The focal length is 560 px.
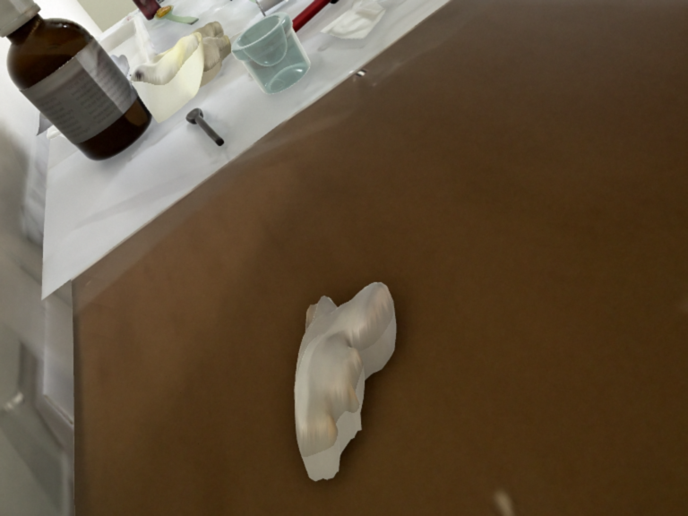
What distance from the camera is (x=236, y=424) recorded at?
0.159 m

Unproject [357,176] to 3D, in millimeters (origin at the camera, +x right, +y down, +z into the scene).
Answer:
(5, -31, 216)

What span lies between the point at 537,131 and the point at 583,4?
0.077 metres

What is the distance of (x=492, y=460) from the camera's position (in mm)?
118

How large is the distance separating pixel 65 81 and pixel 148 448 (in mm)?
249

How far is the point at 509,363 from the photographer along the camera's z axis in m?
0.131

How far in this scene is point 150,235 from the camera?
0.268 metres

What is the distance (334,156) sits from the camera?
0.235m

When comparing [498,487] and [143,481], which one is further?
[143,481]

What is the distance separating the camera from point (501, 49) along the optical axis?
0.750 ft

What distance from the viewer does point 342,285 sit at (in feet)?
0.583

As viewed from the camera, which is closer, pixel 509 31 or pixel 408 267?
pixel 408 267

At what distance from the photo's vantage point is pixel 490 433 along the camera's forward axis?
0.122 m

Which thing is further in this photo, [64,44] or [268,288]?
[64,44]

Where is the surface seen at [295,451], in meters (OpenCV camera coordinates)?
(-0.012, 0.049, 0.143)

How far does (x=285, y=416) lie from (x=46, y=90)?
0.276m

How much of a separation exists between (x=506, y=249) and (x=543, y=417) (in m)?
0.051
